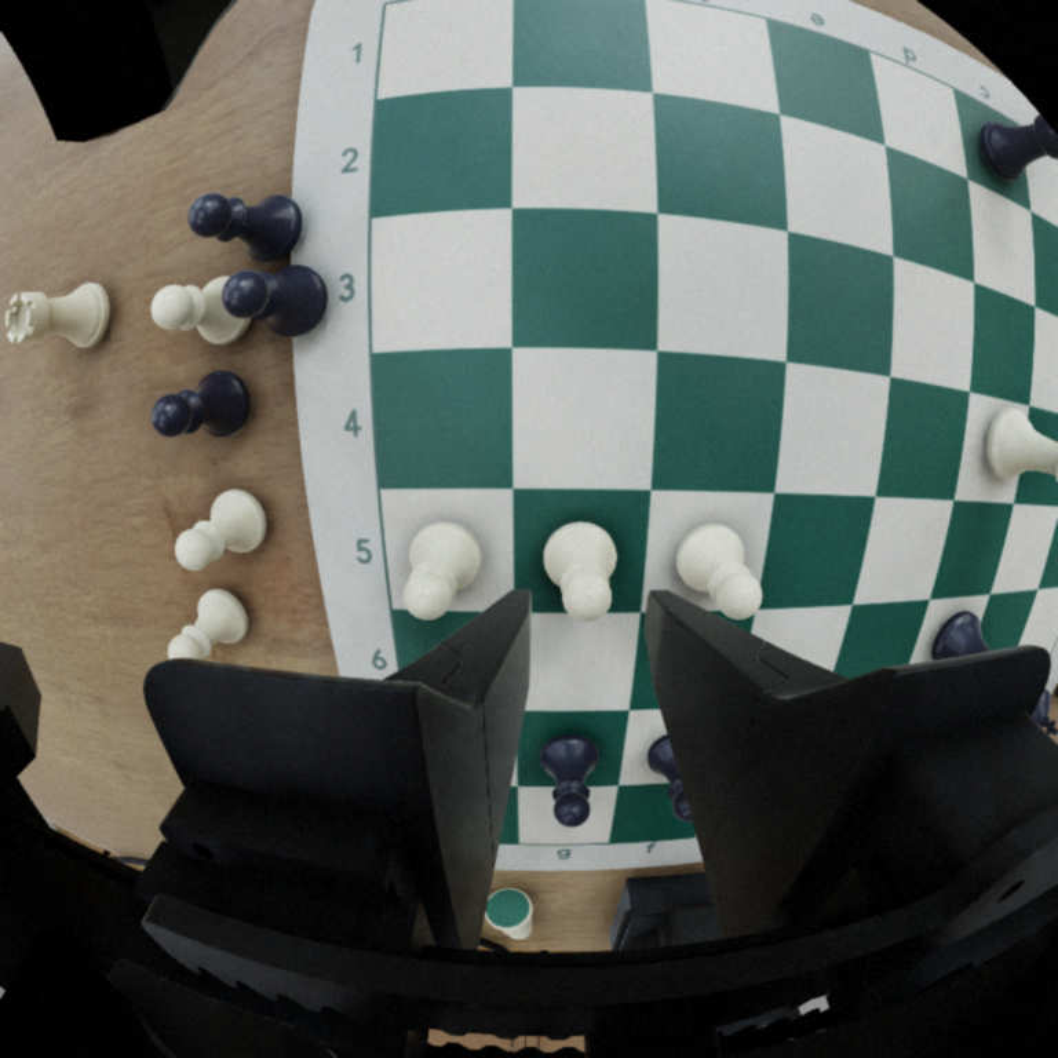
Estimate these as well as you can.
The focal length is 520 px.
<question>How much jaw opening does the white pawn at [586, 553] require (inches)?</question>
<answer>roughly 0.7 in</answer>
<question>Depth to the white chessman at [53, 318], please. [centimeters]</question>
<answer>About 10.4 cm.</answer>
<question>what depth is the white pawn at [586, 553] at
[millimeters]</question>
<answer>The white pawn at [586, 553] sits about 134 mm away.</answer>
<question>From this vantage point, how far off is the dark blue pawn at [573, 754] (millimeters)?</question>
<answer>The dark blue pawn at [573, 754] sits about 162 mm away.</answer>
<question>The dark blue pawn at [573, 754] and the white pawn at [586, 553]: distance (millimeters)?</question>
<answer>It comes to 75 mm.</answer>
